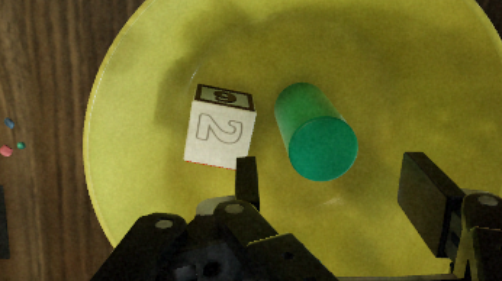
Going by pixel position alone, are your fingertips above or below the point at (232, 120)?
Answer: In the image, the fingertips are below the point at (232, 120).
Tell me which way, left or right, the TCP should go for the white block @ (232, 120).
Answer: Should be left.
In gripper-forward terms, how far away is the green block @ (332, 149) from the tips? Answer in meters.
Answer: 0.014 m or so.
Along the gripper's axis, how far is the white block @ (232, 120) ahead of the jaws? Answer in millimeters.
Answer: Approx. 43 mm.
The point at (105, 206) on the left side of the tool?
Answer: Yes.
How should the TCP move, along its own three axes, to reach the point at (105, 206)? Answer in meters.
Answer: You'd move 0.089 m left, 0.021 m down and 0.016 m forward.
